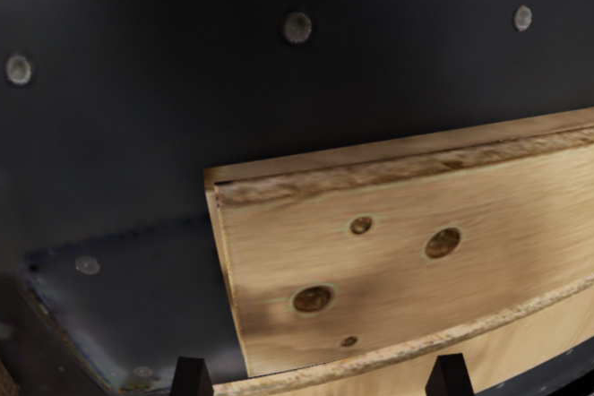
the drilled light wood panel at (546,218) lateral displacement relative to the gripper: 3.7 inches right.
gripper tip distance to pixel (471,343): 6.1 inches.
pixel (533,293) separation from fingertips: 5.4 inches.
